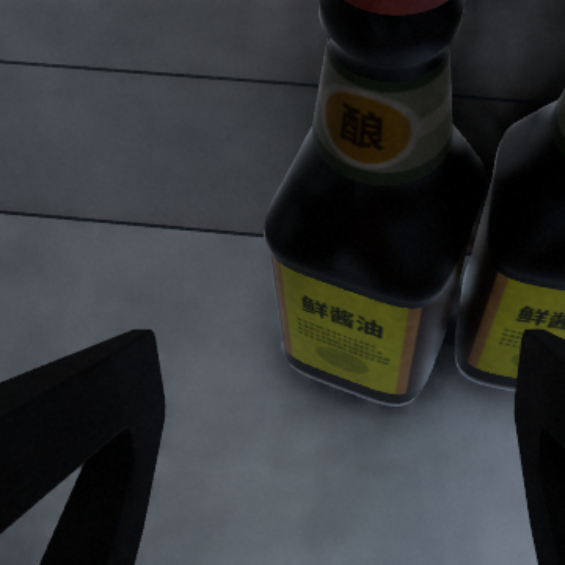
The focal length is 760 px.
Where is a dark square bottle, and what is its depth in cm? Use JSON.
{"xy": [371, 170], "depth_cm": 20.1}
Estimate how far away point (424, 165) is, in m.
0.204
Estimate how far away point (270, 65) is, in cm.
25.4
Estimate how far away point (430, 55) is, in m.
0.173
